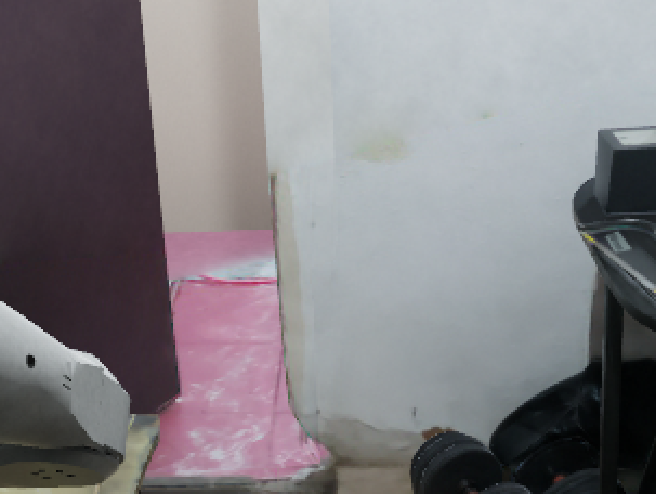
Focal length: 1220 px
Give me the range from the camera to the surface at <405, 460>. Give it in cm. approximately 285 centimetres
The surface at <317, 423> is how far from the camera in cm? approximately 282 centimetres
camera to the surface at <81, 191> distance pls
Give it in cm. approximately 306 centimetres
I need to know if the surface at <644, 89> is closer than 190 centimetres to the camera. no
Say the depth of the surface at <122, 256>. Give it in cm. approximately 324 centimetres
